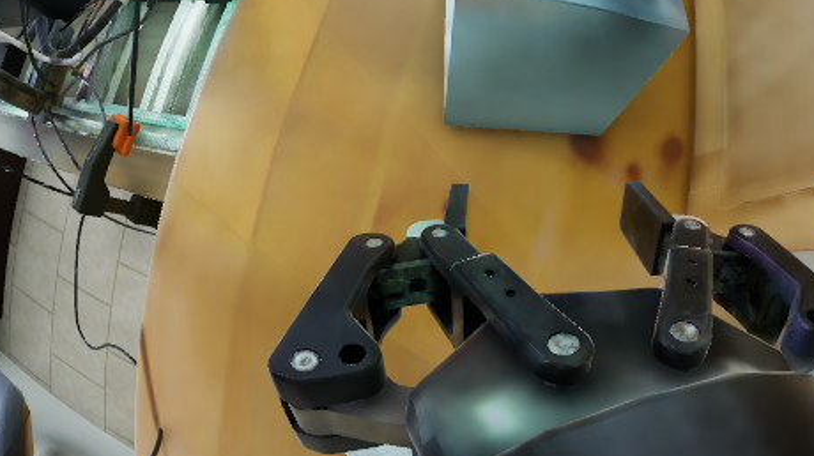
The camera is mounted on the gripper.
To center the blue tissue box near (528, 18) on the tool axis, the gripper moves 0.01 m to the left and 0.07 m up.
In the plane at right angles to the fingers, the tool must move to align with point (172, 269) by 0.25 m to the left and 0.08 m down.
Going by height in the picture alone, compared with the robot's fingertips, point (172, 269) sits lower.
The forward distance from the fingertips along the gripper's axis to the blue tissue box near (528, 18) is 0.03 m.
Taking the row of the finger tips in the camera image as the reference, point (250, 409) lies below it.
